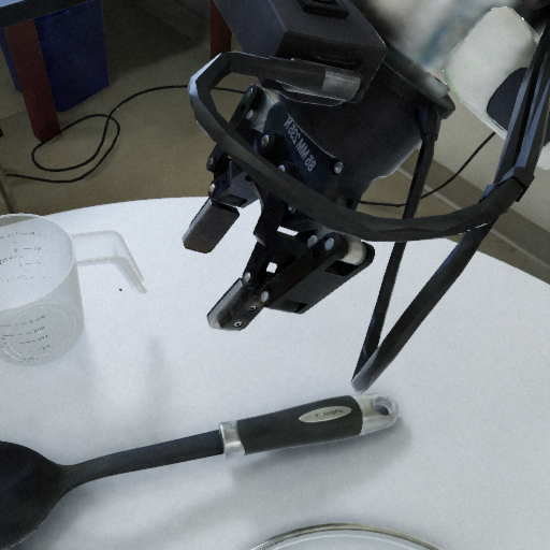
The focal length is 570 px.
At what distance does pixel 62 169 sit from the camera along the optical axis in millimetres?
1607

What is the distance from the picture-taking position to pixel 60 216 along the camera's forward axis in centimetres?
51.2

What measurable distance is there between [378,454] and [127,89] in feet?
5.759

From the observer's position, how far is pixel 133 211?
1.721ft

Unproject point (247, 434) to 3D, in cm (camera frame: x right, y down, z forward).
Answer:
(-1.8, 10.2, 36.6)

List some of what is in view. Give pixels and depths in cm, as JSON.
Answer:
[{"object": "black spoon", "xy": [42, 489], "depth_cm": 35.0}, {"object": "clear measuring cup", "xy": [45, 312], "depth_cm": 36.5}]

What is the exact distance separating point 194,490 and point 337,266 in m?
0.191

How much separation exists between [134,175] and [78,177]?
0.496 feet

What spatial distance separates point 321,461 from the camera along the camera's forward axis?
391 mm

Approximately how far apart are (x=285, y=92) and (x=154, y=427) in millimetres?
285

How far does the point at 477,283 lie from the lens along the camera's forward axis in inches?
19.90

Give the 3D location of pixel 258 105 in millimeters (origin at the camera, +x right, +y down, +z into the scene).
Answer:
(-10, -99, 334)

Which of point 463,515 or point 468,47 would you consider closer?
point 468,47

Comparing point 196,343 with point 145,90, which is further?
point 145,90

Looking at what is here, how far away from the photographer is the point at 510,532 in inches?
14.63

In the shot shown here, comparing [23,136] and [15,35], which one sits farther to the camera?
[23,136]

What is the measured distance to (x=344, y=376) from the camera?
0.434m

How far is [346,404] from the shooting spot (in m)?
0.393
